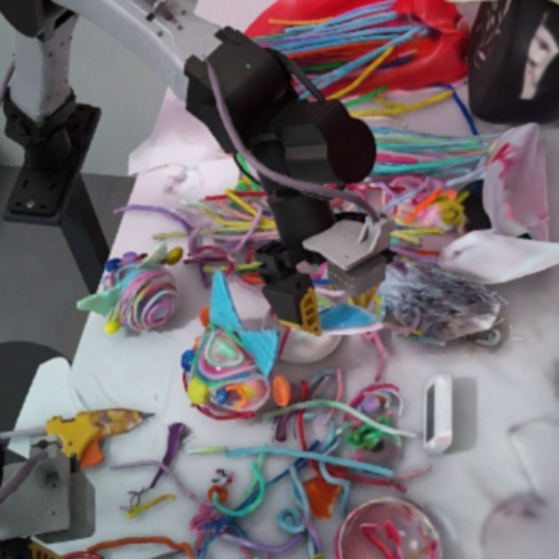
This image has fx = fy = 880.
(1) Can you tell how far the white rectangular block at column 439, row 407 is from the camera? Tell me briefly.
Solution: 958 mm, roughly.
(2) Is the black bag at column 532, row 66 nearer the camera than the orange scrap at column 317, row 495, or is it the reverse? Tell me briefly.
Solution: The orange scrap, it seems.
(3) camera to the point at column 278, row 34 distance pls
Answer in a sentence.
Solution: The point at column 278, row 34 sits about 1236 mm away.
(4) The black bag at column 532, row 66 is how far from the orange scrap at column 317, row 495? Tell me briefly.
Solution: Best guess: 592 mm.
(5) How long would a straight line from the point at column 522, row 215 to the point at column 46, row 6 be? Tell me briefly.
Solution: Around 570 mm.
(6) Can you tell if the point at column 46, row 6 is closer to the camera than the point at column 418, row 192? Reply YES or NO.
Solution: YES
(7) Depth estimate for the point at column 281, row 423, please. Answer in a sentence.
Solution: The depth is 992 mm.
